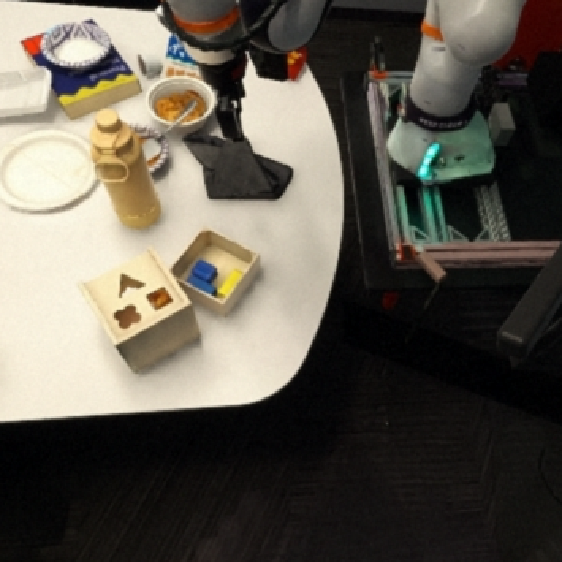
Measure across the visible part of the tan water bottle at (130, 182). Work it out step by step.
Actual size ≈ 8.9 cm
Edge pixels: (106, 191), (151, 176)
Size in the image = sqrt((151 - 106)^2 + (191 - 176)^2) = 47 px
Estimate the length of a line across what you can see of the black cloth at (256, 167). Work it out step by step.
Actual size ≈ 20.2 cm
Edge pixels: (203, 167), (292, 167)
Size in the image = 292 - 203 = 89 px
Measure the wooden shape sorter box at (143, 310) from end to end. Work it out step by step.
Actual size ≈ 18.4 cm
Edge pixels: (117, 266), (169, 352)
Size in the image = sqrt((169 - 117)^2 + (352 - 266)^2) = 100 px
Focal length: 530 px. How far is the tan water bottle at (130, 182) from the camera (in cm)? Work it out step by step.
Distance = focal length * actual size / size in the image = 530 * 8.9 / 47 = 100.4 cm
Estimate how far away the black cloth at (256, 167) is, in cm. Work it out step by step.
Distance = focal length * actual size / size in the image = 530 * 20.2 / 89 = 120.3 cm
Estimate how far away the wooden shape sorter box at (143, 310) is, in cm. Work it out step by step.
Distance = focal length * actual size / size in the image = 530 * 18.4 / 100 = 97.5 cm
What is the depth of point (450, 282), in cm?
102.2
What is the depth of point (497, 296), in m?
2.000
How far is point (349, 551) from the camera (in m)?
1.561
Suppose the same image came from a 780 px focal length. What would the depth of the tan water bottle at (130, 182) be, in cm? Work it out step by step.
Distance = focal length * actual size / size in the image = 780 * 8.9 / 47 = 147.7 cm
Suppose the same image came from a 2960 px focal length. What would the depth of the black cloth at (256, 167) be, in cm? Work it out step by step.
Distance = focal length * actual size / size in the image = 2960 * 20.2 / 89 = 671.8 cm
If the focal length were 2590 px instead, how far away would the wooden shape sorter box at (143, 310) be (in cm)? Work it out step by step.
Distance = focal length * actual size / size in the image = 2590 * 18.4 / 100 = 476.6 cm
